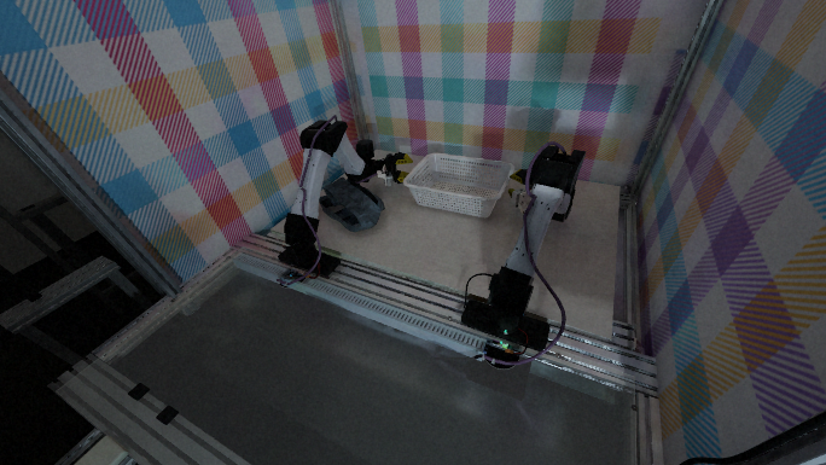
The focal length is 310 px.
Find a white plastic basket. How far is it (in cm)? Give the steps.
Pixel: (505, 174)
Endpoints: (407, 175), (504, 191)
Span in the image = √((504 − 407)² + (191 − 175)²) = 98 px
Real span ≈ 35.6 cm
Depth = focal length × real span ÷ span in the image = 310 × 35.6 ÷ 98 = 112.6 cm
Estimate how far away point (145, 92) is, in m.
0.764
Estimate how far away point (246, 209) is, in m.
1.083
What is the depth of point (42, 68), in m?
0.615
